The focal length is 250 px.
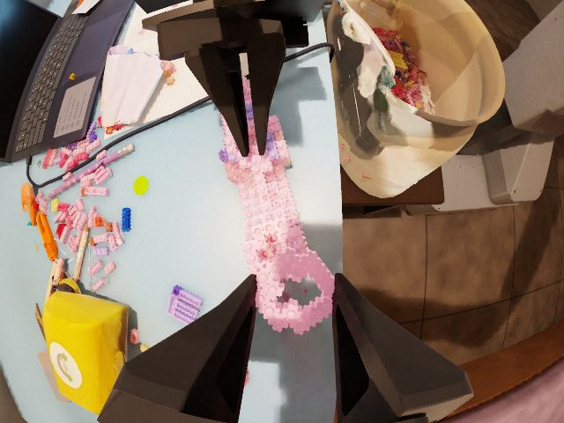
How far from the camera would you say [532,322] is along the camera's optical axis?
816mm

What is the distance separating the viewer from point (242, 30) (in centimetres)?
10.4

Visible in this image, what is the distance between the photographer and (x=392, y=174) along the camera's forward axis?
0.315 metres

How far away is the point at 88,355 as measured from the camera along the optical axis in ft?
0.455

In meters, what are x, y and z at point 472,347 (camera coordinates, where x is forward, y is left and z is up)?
(0.844, -0.953, -0.680)

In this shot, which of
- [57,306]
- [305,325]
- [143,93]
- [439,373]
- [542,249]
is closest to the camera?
[439,373]

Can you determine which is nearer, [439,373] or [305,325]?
[439,373]

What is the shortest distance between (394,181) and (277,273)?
0.942 ft

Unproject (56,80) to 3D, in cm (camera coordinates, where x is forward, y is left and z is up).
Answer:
(23.5, 35.6, 20.7)

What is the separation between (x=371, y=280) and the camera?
0.911 m

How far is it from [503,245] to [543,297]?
590 mm

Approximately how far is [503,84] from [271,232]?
0.325 m

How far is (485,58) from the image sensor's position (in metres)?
0.209

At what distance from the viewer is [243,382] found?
8.7 cm

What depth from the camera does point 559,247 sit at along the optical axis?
2.748ft

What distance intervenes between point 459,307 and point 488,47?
108.4 cm

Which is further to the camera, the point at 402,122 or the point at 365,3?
the point at 365,3
